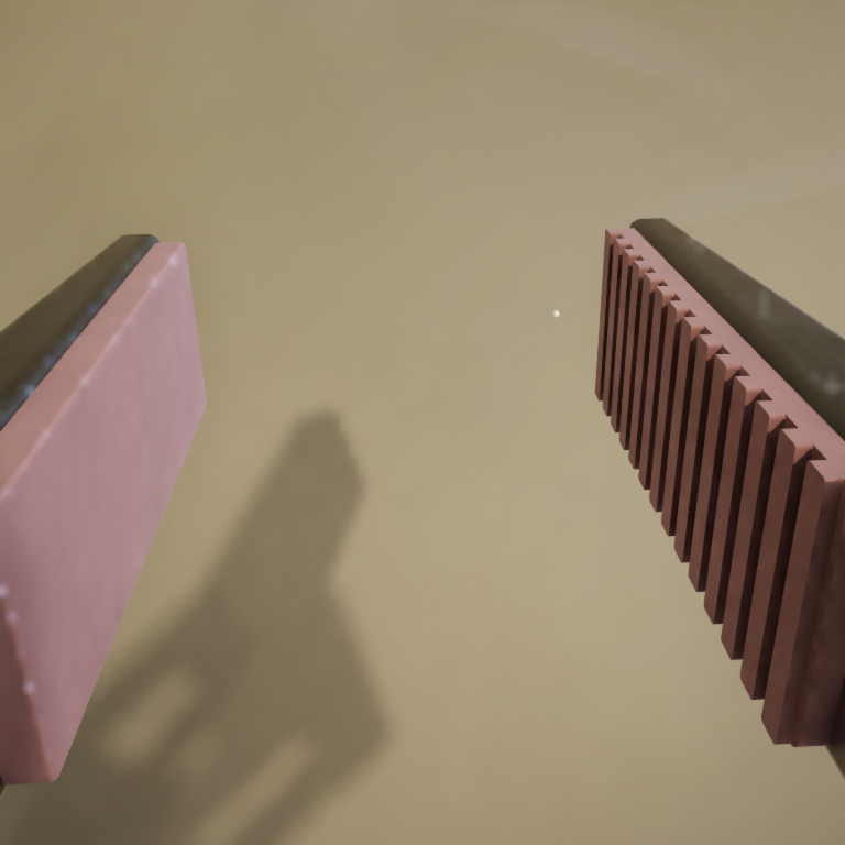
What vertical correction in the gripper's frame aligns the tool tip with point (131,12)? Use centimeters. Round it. Go 3 cm up.
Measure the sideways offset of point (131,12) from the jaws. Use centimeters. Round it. I'd say 6 cm to the left.
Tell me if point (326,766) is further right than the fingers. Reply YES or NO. NO
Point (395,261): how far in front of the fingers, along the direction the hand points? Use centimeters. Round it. Point (395,261): 9 cm.
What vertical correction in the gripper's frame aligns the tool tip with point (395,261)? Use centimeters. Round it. It's 2 cm down.
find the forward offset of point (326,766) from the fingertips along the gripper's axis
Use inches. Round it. Approximately 1 in.
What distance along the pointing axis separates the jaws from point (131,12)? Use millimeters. 125 mm from the fingertips.
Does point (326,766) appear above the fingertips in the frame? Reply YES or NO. NO.
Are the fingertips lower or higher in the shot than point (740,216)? In the shot, the fingertips appear lower than point (740,216).
